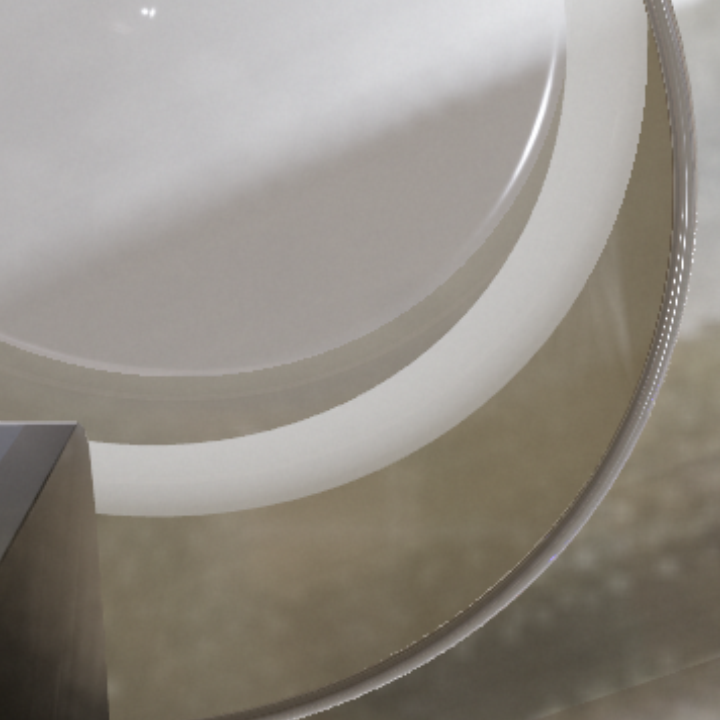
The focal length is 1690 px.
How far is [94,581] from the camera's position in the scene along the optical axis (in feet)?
0.251

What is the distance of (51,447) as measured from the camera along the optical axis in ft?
0.232

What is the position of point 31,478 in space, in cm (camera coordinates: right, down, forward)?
(-1.3, 0.5, 6.8)

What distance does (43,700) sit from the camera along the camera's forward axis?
0.067 m

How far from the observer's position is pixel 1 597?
0.201 feet

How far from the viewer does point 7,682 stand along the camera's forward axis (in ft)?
0.203

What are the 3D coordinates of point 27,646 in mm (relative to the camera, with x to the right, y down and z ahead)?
(-12, 11, 64)

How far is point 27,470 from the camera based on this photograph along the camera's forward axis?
0.069 metres

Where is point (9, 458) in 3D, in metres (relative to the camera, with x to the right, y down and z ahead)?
(-0.014, 0.004, 0.070)

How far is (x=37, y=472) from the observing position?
0.068m

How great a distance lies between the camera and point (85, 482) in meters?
0.075

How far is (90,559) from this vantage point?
7.6 centimetres
